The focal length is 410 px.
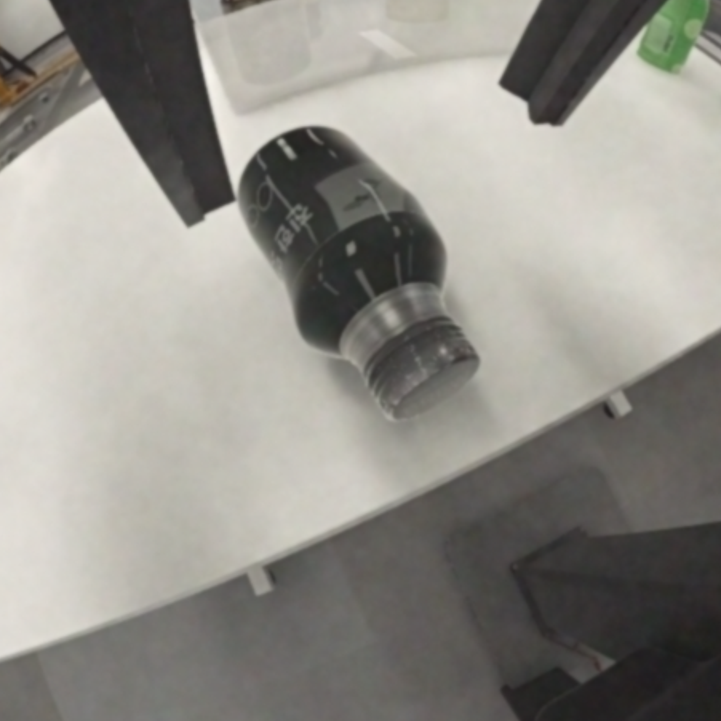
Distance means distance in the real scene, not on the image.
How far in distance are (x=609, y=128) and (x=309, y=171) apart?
0.263m

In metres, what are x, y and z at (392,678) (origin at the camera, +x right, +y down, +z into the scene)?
(0.049, 0.704, 0.723)

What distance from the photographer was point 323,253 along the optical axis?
132mm

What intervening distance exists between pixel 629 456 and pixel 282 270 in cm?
103.7

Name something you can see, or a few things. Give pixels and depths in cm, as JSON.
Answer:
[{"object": "black bottle", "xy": [320, 218], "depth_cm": 13.7}]

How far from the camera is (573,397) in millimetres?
164

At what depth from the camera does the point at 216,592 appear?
0.854 meters

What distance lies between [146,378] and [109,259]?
0.107 m

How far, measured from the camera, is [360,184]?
0.460ft

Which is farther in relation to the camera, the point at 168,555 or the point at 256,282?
the point at 256,282

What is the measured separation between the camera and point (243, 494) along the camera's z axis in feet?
0.536

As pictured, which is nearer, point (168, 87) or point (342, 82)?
point (168, 87)

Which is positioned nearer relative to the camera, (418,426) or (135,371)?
(418,426)

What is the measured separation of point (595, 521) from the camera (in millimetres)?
777

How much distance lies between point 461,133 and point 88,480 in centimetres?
30.6

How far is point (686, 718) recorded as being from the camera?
0.424 feet

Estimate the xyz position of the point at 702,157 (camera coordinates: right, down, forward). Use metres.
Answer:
(0.279, -0.191, 0.238)

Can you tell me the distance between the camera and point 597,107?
26.6 centimetres
